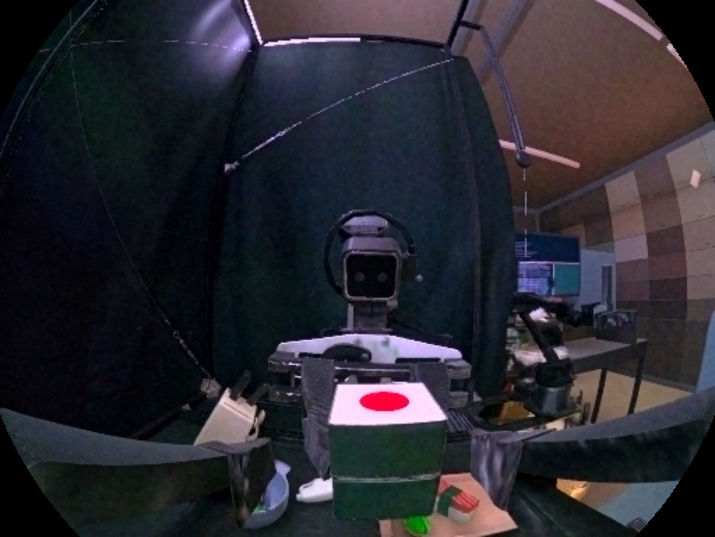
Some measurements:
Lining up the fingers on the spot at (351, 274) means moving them zero inches left and three inches up.
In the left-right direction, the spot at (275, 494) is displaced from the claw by five inches left.
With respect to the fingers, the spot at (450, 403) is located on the right.
